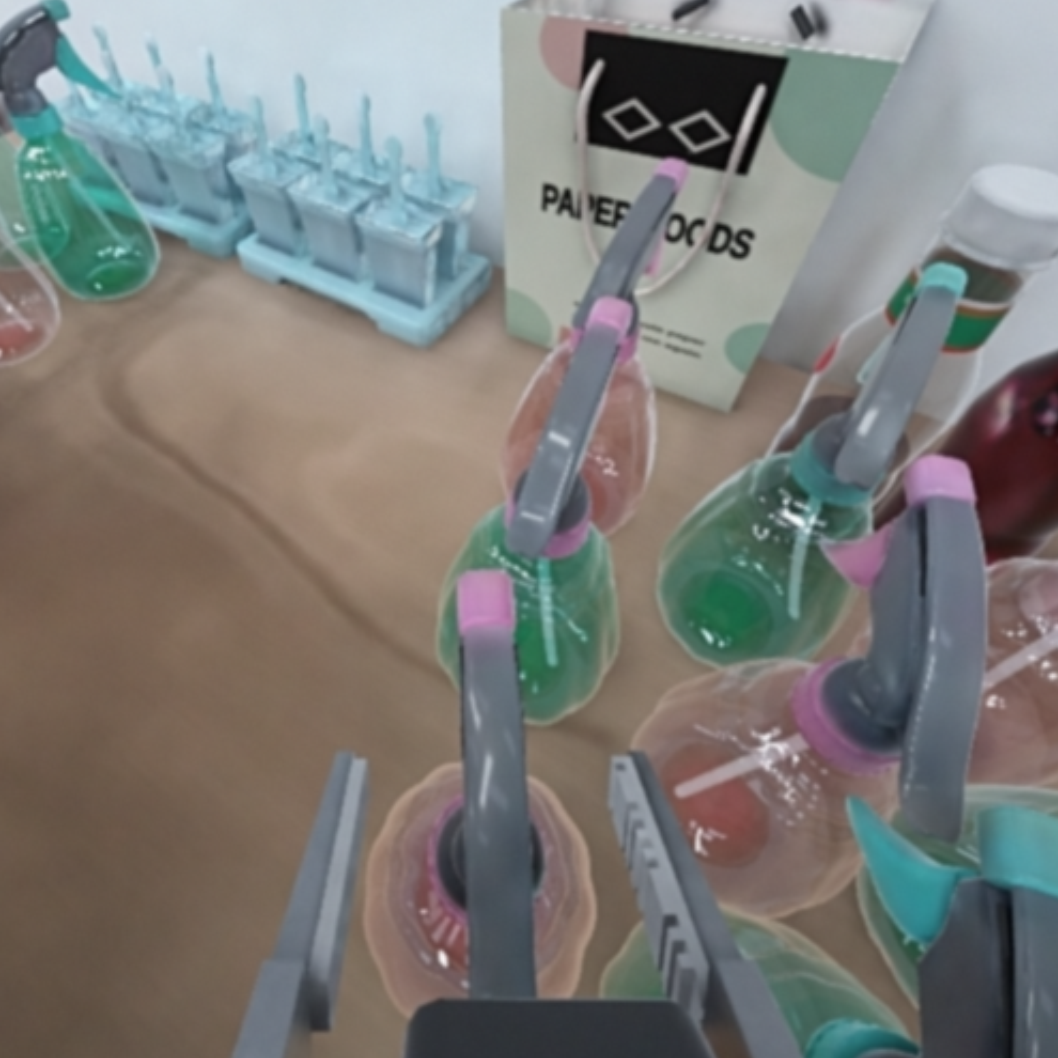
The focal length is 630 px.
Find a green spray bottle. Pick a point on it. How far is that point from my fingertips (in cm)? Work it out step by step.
Where the fingertips would meet: at (490, 778), depth ~ 13.4 cm
Green spray bottle: at (95, 253), depth ~ 48.9 cm
Ahead = object depth - fingertip depth = 48.9 - 13.4 = 35.5 cm
Right of the fingertips ~ -28.6 cm
Down from the fingertips ~ -22.2 cm
Straight-line distance = sqrt(ahead**2 + right**2 + down**2) = sqrt(35.5**2 + (-28.6)**2 + (-22.2)**2) = 50.7 cm
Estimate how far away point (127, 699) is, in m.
0.323
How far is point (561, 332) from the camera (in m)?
0.471
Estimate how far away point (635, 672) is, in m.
0.332
